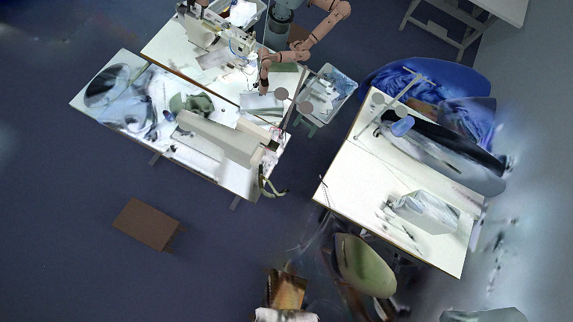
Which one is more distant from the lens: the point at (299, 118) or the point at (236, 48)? the point at (299, 118)
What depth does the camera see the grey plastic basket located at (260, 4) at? 2.64 m
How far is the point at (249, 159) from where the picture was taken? 1.72 m
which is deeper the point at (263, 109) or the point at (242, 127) the point at (263, 109)
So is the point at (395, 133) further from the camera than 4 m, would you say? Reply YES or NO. NO
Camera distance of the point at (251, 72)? 2.13 m
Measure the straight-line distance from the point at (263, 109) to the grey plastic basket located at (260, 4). 1.20 m
